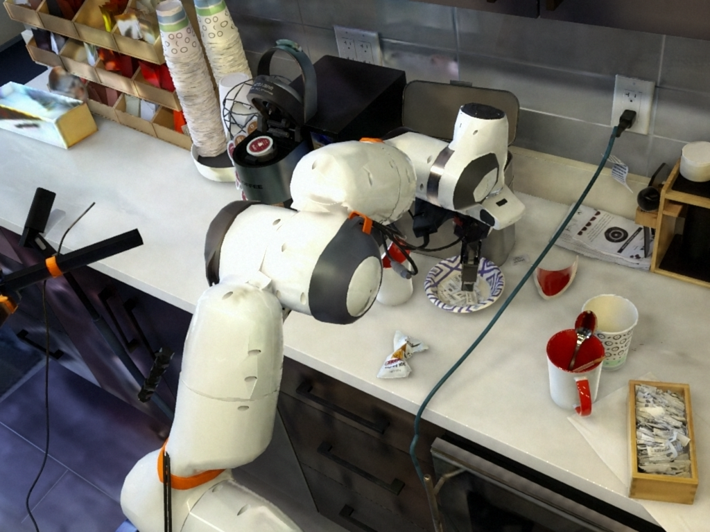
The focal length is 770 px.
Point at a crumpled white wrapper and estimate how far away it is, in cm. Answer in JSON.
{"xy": [405, 343], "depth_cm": 140.2}
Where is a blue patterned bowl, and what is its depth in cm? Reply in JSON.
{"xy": [488, 286], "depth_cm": 150.1}
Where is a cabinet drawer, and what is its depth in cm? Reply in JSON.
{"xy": [353, 505], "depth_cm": 186.4}
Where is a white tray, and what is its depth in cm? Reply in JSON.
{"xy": [215, 169], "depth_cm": 186.7}
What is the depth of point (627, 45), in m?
1.350
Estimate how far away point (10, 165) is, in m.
2.131
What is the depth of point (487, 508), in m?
1.342
